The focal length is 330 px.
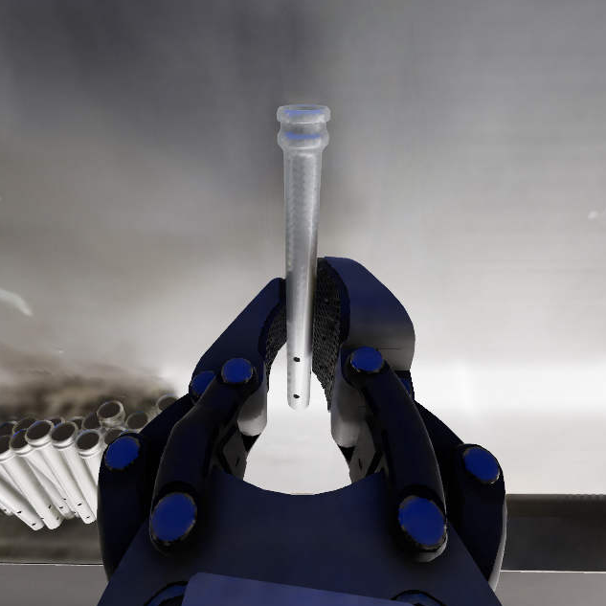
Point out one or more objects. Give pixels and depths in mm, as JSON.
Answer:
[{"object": "metal rod", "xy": [115, 416], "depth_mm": 201}]

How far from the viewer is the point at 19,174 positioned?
0.424ft

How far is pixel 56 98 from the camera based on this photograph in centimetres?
11.4

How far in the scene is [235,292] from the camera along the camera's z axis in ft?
0.537

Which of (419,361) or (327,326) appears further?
(419,361)

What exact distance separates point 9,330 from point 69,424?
0.067 m

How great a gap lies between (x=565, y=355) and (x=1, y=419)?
1.173ft

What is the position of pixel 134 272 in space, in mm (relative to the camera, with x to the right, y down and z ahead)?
(-81, -15, 156)

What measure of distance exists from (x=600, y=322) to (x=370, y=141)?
0.503ft

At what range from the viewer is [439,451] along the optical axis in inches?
3.38

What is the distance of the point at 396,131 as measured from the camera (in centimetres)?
12.3

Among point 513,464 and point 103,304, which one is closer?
point 103,304

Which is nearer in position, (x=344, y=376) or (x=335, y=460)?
(x=344, y=376)

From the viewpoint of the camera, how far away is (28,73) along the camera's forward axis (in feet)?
0.361

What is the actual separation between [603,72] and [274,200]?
0.119m

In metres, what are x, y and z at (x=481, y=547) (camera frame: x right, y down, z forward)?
(0.035, 0.047, 0.067)

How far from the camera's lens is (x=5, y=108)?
11.6 cm

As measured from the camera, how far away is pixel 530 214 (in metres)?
0.143
